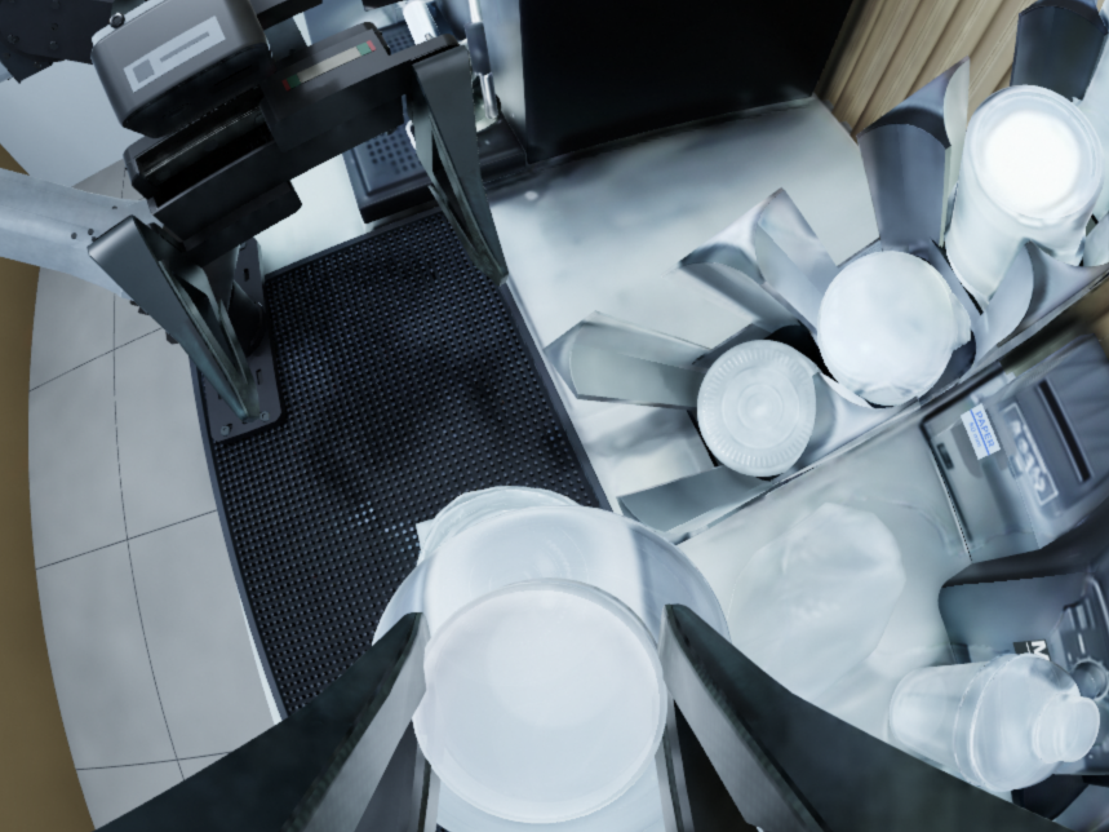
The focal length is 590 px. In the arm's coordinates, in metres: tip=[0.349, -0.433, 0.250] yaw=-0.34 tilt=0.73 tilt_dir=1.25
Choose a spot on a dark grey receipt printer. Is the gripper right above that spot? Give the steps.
Dark grey receipt printer: pixel (1015, 465)
Going straight down, the gripper lands at: (546, 619)
Gap right in the image ≈ 0.362 m
Gap up in the image ≈ 0.065 m
Image right, in the arm's axes = (cos(yaw), sin(yaw)) = (cos(-0.34), sin(-0.34)) = (0.943, -0.333)
Image up, in the arm's axes = (-sin(yaw), cos(yaw)) = (0.333, 0.943)
Move = gap right * image right + gap up * image up = 0.362 * (0.943, -0.333) + 0.065 * (0.333, 0.943) = (0.363, -0.059) m
Goal = tip + move = (0.349, -0.433) + (0.363, -0.059) = (0.712, -0.492) m
Length of the move = sqrt(0.363^2 + (-0.059)^2) = 0.368 m
Lined up (within 0.02 m)? 0.368 >= 0.02, so no
